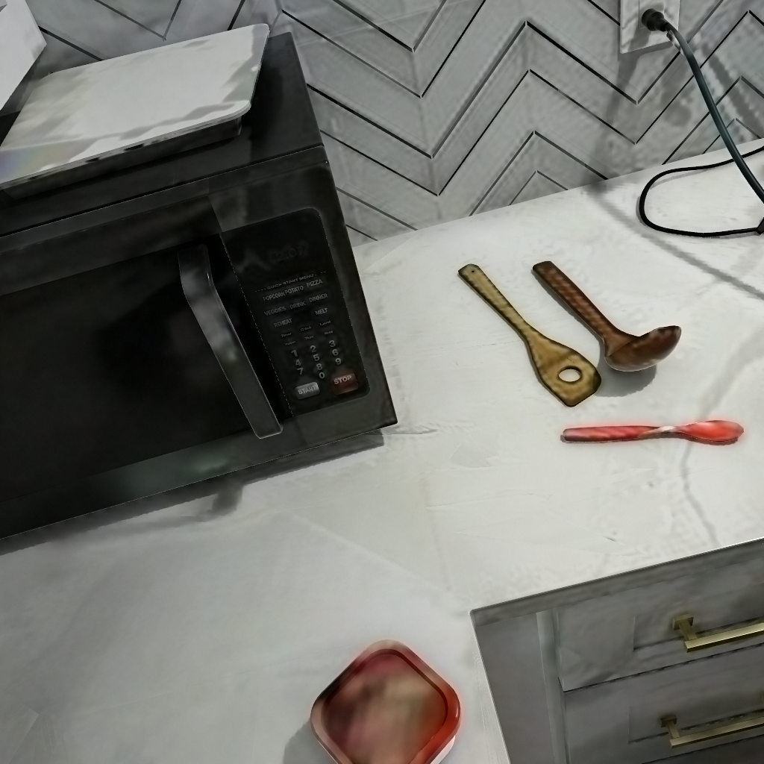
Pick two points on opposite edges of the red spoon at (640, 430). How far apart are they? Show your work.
Physical size ~ 16.6 cm
Edge pixels: (564, 430), (743, 430)
Size in pixels = 743 - 564 = 179 px
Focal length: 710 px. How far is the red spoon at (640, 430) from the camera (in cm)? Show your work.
Depth = focal length * physical size / size in pixels = 710 * 16.6 / 179 = 65.8 cm
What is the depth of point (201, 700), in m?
0.604
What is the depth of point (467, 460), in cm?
73.3
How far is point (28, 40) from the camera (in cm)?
79.2
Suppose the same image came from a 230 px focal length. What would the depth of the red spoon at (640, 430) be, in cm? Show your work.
Depth = focal length * physical size / size in pixels = 230 * 16.6 / 179 = 21.3 cm
